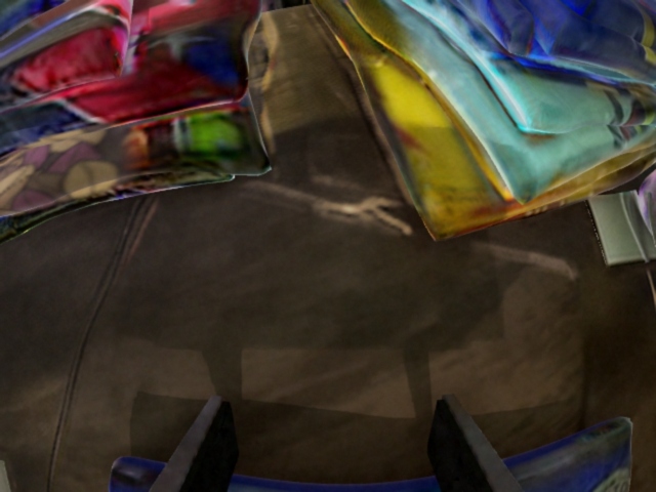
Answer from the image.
Seen from the camera, the flat grey rectangle located at (618, 219) lies at a depth of 5.5 in.
The spot at (422, 4) sits 4.7 in from the camera.
In this photo, of the spot at (507, 46) and the spot at (633, 240), the more distant one is the spot at (633, 240).
In camera coordinates, the spot at (543, 167) has a depth of 3.8 in.
Of the spot at (122, 36) and the spot at (227, 419), the more remote from the camera is the spot at (227, 419).
